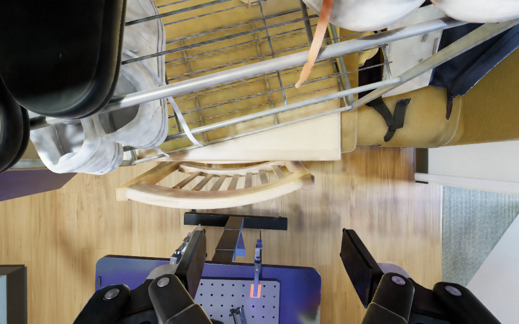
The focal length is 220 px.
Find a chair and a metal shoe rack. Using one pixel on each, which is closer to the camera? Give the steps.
Chair: pixel (192, 198), depth ≈ 50.4 cm
Metal shoe rack: pixel (360, 44), depth ≈ 18.8 cm
Compare the depths: 18.8 < 50.4
Answer: metal shoe rack
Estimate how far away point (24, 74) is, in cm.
16.5
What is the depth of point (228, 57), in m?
0.602
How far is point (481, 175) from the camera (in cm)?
97.3
